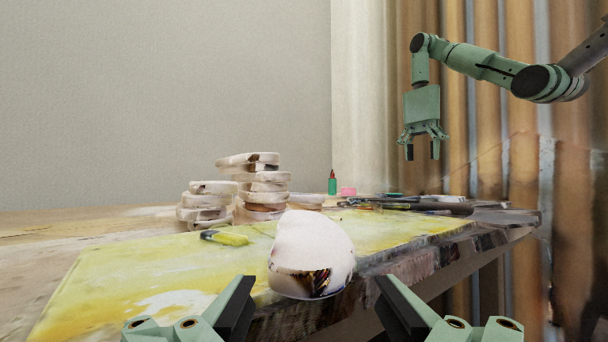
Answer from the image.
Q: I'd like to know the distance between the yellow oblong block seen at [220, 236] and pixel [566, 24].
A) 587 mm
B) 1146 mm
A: B) 1146 mm
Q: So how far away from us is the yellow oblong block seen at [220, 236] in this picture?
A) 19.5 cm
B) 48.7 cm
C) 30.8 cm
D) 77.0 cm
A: C) 30.8 cm
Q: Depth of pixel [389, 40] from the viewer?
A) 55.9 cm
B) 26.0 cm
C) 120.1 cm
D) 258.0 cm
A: C) 120.1 cm
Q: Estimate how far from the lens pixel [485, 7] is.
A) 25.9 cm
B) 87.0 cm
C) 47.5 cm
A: B) 87.0 cm
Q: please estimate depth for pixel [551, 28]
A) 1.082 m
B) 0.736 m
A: B) 0.736 m
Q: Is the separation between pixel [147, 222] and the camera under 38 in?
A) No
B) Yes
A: B) Yes
